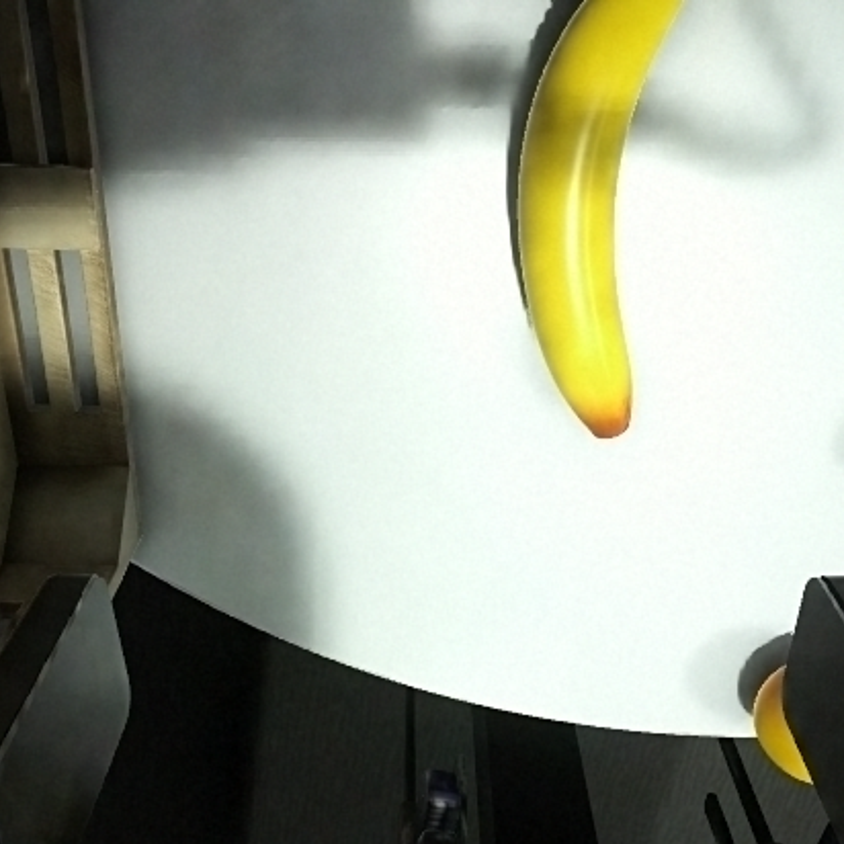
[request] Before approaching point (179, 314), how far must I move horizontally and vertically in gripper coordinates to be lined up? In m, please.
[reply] 0.106 m left; 0.054 m down
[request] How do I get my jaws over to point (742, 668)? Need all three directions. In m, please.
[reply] 0.149 m right; 0.236 m down; 0.284 m forward
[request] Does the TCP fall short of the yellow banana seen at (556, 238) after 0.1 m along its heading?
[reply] yes
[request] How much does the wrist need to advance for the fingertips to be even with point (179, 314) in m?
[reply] 0.281 m
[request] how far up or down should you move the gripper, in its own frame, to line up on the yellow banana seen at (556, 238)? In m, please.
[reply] 0.015 m down
